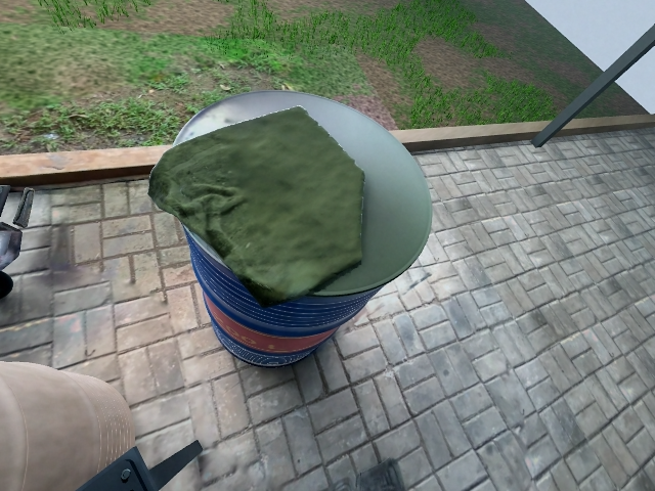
Question: Exceeds 30 cm in width: the green cloth? Reply YES or NO.
Answer: YES.

Question: what depth is the green cloth at
Answer: The distance between the camera and the green cloth comes out to 50.9 cm.

